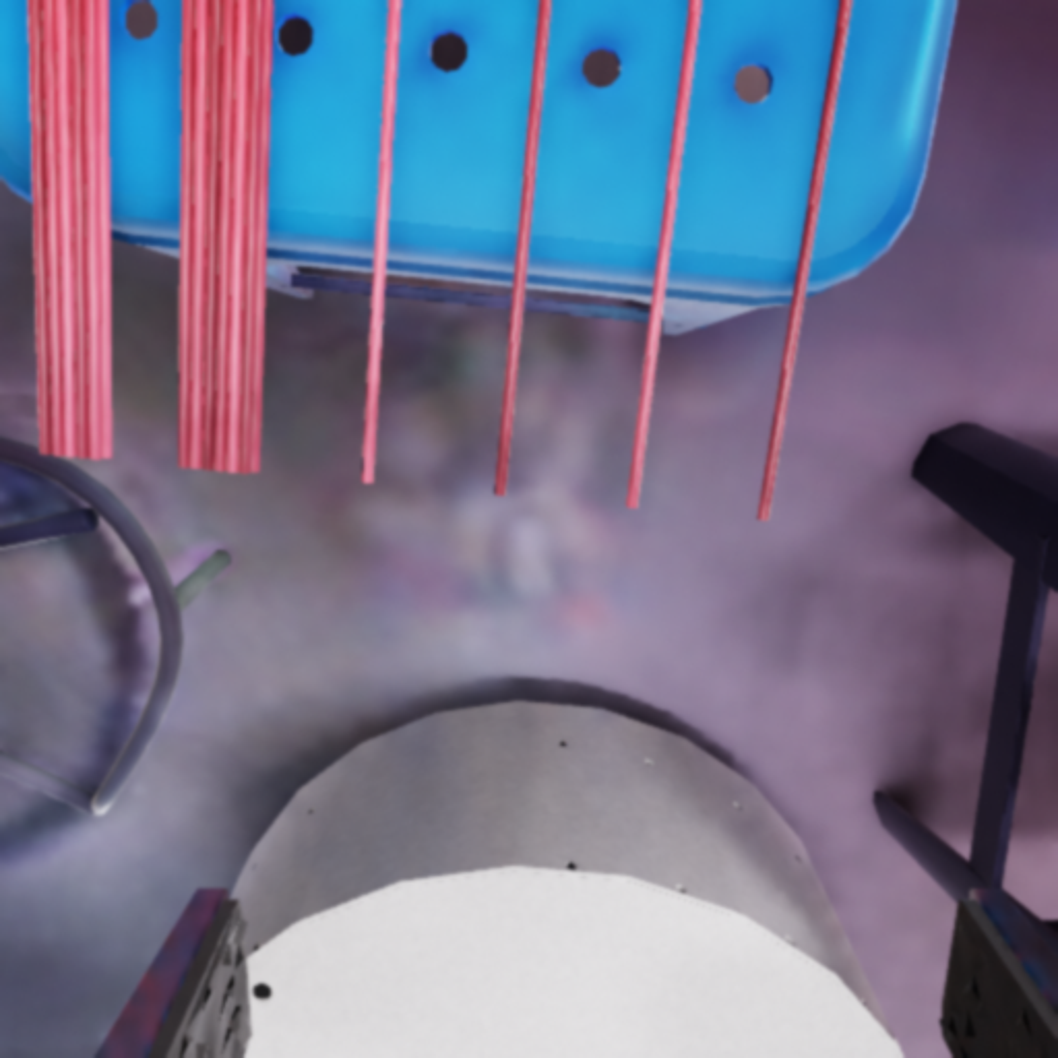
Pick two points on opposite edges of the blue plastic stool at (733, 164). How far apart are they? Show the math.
Actual size ≈ 3.7 cm
Edge pixels: (682, 158), (811, 175)
Size in pixels = √((811 - 682)² + (175 - 158)²) = 130 px
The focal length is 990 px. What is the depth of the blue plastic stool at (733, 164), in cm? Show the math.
Distance = focal length · actual size / size in pixels = 990 · 3.7 / 130 = 28.2 cm
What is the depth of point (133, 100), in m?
0.273
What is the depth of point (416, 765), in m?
0.687
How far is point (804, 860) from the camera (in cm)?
74.0
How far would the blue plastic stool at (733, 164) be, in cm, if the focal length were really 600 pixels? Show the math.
Distance = focal length · actual size / size in pixels = 600 · 3.7 / 130 = 17.1 cm
